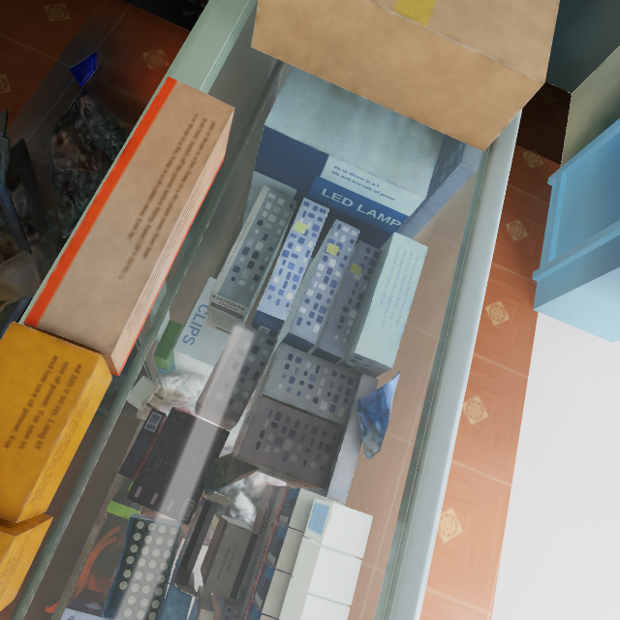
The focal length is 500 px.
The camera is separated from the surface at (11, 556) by 0.28 meters.
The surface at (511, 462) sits 1.74 meters from the camera.
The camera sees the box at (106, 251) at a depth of 0.36 meters.
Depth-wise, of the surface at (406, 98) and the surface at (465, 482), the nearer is the surface at (406, 98).
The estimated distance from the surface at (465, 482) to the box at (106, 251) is 1.61 meters.
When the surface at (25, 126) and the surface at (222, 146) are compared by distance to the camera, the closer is the surface at (222, 146).
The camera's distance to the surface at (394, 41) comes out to 0.49 meters.
